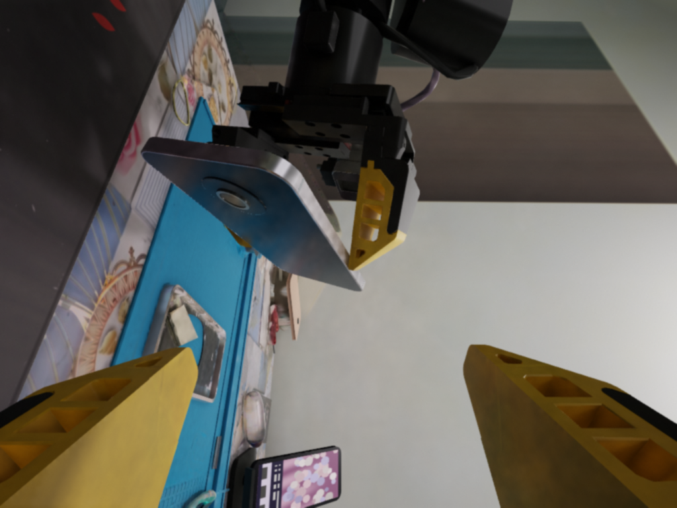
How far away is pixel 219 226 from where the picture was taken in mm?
387

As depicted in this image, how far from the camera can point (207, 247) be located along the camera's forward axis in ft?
1.152

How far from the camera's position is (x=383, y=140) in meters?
0.159

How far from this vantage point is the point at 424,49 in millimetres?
208

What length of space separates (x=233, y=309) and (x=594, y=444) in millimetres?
430

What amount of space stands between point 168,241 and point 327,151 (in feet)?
0.510

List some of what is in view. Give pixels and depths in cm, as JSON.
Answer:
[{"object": "light tan rectangular slab", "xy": [295, 327], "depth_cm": 65.7}, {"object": "phone", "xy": [315, 475], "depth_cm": 48.6}, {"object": "smartphone housing", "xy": [297, 244], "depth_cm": 18.2}, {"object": "small translucent bottle", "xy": [254, 410], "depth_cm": 49.9}]

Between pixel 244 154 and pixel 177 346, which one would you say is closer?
pixel 244 154

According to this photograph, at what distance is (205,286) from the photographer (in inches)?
13.71

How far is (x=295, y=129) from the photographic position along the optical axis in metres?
0.192

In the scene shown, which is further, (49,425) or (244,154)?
(244,154)

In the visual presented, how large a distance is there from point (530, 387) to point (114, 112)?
10.09 inches

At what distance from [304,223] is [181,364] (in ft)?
0.245

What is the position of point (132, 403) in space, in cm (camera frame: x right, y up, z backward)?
(-5.1, -3.7, -7.9)

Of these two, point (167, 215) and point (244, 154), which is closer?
point (244, 154)

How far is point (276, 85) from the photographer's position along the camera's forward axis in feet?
0.601

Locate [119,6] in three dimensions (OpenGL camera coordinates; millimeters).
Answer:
(-141, 159, -205)

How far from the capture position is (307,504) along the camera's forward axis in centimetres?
46.5
